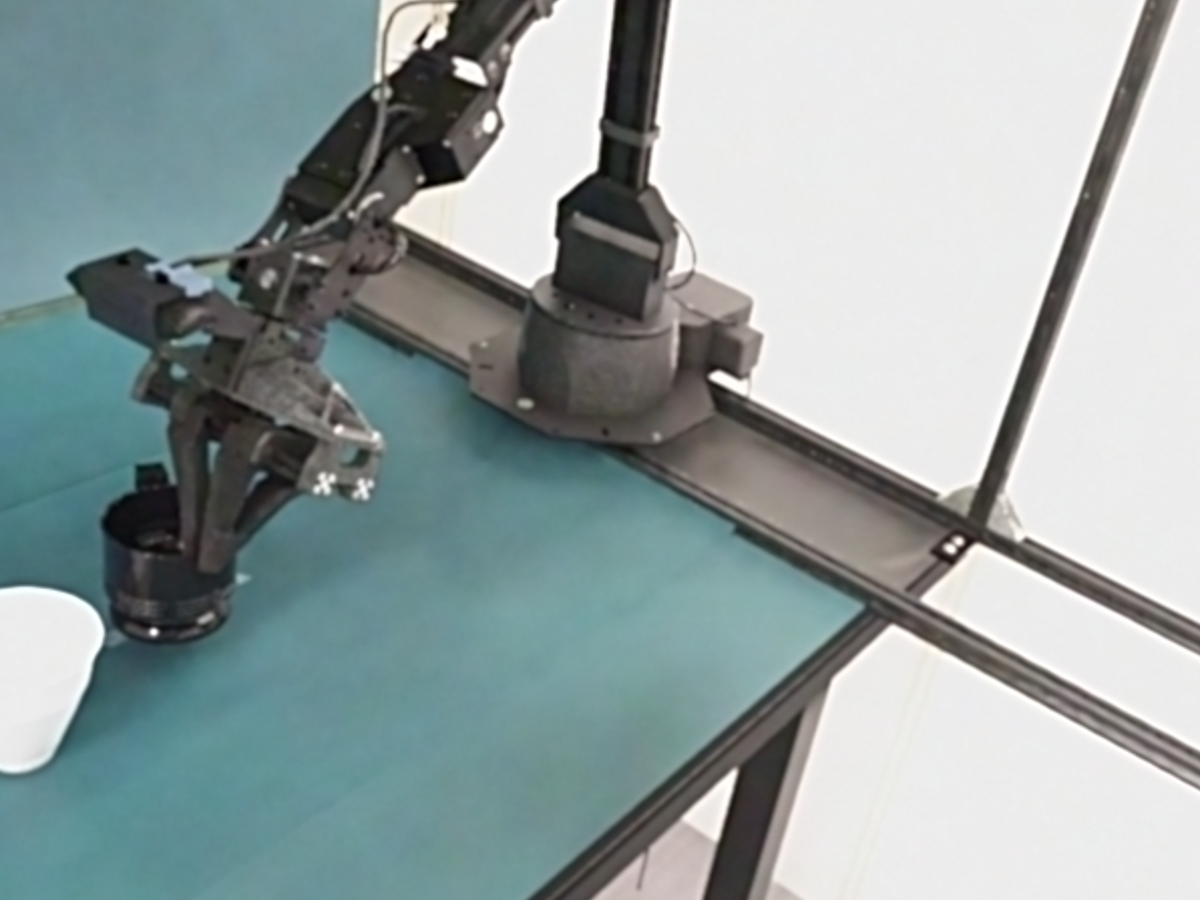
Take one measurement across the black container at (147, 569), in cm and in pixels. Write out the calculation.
Physical size ≈ 11.1 cm
Edge pixels: (164, 464), (174, 644)
Size in pixels = sqrt((174 - 164)^2 + (644 - 464)^2) = 180 px
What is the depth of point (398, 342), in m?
1.179
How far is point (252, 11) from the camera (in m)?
1.176
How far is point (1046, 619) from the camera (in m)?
1.353
